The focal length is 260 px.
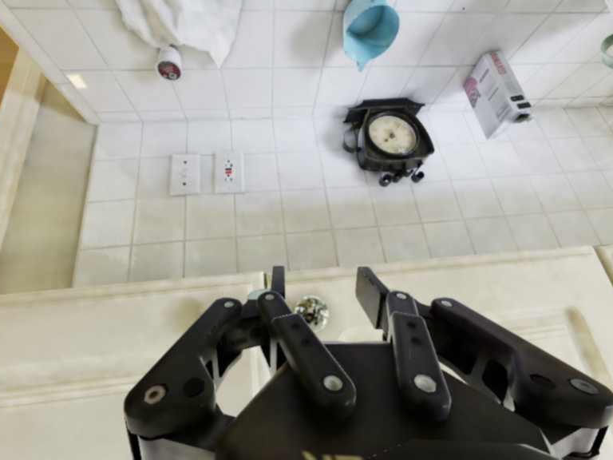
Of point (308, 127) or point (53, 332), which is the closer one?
point (53, 332)

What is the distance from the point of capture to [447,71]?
655 mm

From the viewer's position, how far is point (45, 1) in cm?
38.4

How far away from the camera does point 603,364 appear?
276mm

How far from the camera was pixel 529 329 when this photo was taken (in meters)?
0.28

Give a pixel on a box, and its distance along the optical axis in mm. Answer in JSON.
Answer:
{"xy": [505, 101], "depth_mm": 585}

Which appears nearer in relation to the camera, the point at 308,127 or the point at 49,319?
the point at 49,319

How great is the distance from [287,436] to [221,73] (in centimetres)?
65.6

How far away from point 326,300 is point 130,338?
177 millimetres

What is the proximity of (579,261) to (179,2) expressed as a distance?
64.4 centimetres

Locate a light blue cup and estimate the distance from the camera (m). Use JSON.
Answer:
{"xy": [370, 20], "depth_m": 0.501}

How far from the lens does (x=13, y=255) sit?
495 millimetres

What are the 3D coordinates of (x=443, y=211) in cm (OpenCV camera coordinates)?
(33.3, -4.6, 67.3)

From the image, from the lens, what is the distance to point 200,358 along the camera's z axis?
82 millimetres

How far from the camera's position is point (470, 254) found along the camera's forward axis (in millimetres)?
642

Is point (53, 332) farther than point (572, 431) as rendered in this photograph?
Yes

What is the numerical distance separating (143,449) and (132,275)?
0.55m

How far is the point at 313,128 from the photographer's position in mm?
707

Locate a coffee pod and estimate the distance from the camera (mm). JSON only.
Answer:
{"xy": [168, 70], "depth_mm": 480}

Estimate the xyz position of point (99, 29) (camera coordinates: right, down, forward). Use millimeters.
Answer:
(-371, -356, 433)
